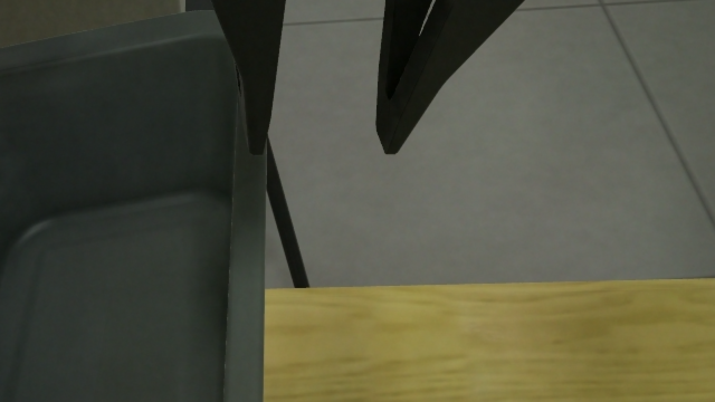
How much distance lies between the point at <407, 322> and the point at <47, 268>, point to point in centimetres? Round it.

Looks like 26 cm.

Is the gap between the camera and the point at <429, 318> smaller than 100 cm? (yes/no)

Yes

Is it the case that the point at <699, 218> is closer to the camera than the point at <47, 268>? (yes/no)

No

